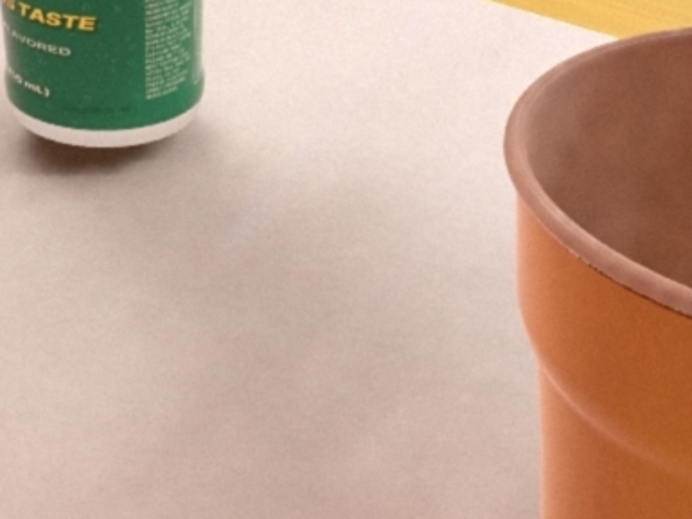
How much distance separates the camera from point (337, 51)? 0.519 metres.
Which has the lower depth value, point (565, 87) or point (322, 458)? Point (565, 87).
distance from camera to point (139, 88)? 0.435 metres.
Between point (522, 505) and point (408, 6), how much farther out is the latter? 0.220 metres.
